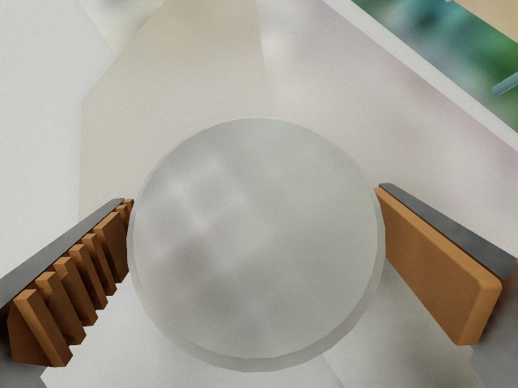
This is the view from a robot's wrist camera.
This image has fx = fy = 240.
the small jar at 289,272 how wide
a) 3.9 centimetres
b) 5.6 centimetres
b
